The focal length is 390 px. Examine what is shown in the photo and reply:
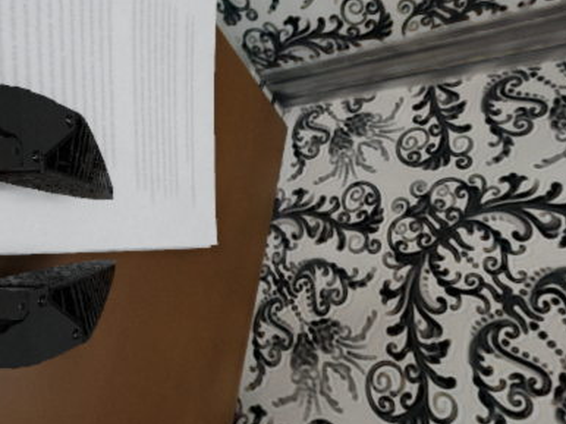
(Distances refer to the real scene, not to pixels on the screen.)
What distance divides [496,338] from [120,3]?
1.144 feet

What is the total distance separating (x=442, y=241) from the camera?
1.175ft

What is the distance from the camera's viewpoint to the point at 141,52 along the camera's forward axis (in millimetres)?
263

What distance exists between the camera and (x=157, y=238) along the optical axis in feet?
0.88

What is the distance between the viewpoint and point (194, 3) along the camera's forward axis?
0.32m

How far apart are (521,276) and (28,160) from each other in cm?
33.7

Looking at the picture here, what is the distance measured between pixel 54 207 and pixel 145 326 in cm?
10.9

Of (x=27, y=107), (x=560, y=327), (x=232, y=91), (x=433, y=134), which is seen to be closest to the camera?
(x=27, y=107)

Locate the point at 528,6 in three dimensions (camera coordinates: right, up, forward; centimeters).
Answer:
(21.5, 17.8, 39.5)

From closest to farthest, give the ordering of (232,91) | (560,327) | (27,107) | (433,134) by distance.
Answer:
(27,107)
(560,327)
(232,91)
(433,134)

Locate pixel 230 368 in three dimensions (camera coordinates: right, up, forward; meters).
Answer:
(-0.051, -0.152, 0.358)

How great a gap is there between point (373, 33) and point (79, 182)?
38.3cm

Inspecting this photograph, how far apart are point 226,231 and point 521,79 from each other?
30.9cm

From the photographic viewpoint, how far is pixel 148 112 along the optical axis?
0.27 metres

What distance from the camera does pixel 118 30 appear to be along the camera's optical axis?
0.806 feet

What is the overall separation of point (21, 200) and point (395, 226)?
1.012ft

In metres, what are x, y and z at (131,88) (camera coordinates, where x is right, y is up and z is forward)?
(-0.099, 0.077, 0.253)

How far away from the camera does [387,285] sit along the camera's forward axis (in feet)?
1.18

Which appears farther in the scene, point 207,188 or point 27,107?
point 207,188

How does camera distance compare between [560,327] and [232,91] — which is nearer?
[560,327]

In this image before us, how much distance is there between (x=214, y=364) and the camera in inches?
13.21

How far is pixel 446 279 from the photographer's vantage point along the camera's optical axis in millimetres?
340
